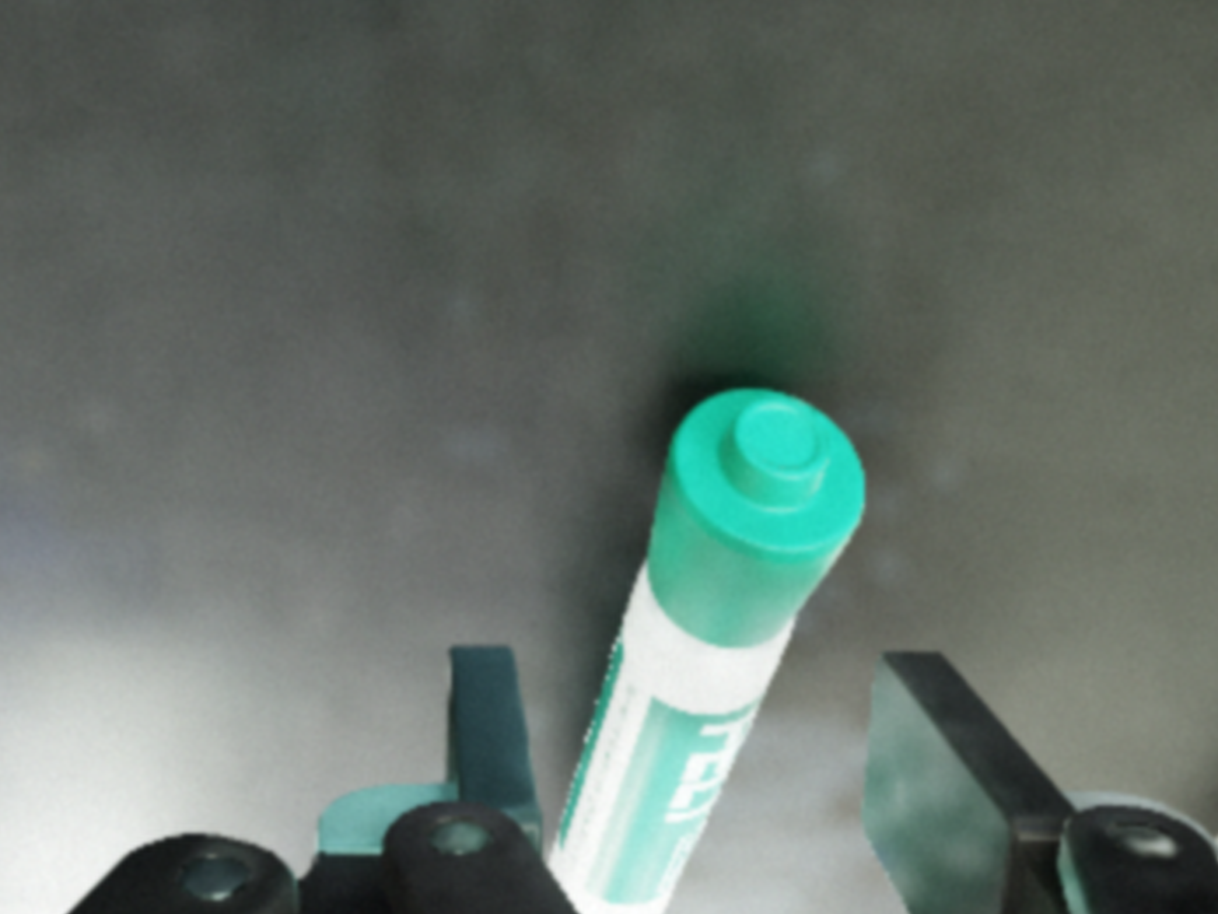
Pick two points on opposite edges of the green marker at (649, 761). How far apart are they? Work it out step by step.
Actual size: about 1.8 cm
Endpoints: (588, 737), (720, 790)
Size in the image = sqrt((720 - 588)^2 + (790 - 737)^2) = 142 px
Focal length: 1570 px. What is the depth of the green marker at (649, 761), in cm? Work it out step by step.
Depth = focal length * actual size / size in the image = 1570 * 1.8 / 142 = 19.9 cm
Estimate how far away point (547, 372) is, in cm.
15.4
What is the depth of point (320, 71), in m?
0.123
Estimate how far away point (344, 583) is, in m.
0.187
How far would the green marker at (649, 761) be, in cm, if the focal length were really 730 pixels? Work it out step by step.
Depth = focal length * actual size / size in the image = 730 * 1.8 / 142 = 9.3 cm
